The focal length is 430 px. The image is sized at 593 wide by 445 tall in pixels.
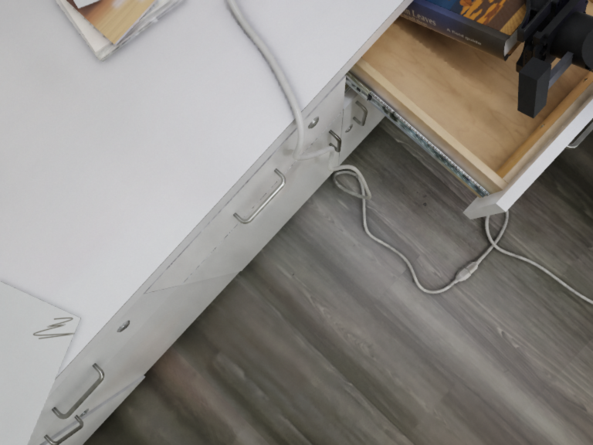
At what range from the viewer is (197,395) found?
1.452 meters

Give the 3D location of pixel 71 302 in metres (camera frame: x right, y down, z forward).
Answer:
(-0.317, 0.112, 0.606)

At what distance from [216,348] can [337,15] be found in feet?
3.807

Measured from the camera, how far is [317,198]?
1462 mm

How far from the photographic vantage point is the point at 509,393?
1374mm

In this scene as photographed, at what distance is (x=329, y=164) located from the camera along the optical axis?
2.929 feet

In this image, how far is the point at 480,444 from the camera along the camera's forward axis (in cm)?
137.1

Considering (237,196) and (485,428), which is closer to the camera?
(237,196)

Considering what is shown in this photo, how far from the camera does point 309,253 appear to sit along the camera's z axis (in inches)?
57.18

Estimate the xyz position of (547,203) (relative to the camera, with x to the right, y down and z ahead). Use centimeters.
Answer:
(81.8, -6.2, 140.2)

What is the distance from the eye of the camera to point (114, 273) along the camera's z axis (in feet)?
1.980

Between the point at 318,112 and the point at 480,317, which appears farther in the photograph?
the point at 480,317

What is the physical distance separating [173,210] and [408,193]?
3.290 feet

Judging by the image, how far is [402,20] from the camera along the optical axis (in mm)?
755

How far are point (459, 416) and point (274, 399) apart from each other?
23.62 inches

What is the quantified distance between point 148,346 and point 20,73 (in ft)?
2.165
